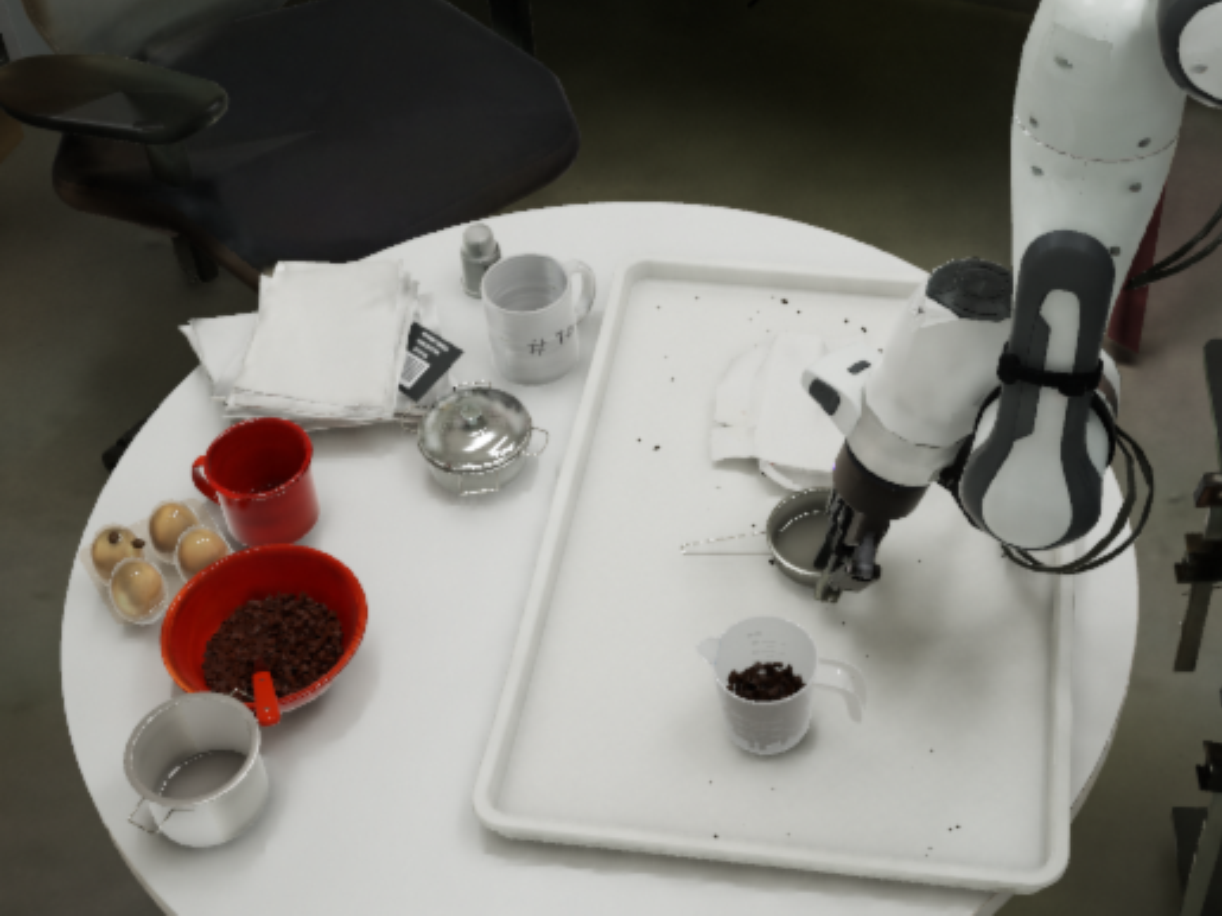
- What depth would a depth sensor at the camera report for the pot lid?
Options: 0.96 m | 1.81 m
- 1.81 m
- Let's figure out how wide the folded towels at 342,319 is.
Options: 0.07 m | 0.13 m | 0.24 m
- 0.13 m
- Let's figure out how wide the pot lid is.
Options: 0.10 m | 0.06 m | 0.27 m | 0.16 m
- 0.10 m
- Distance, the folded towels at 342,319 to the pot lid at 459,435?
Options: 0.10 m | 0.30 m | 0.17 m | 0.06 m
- 0.17 m
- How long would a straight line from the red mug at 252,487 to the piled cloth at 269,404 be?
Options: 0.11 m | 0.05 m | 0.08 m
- 0.08 m
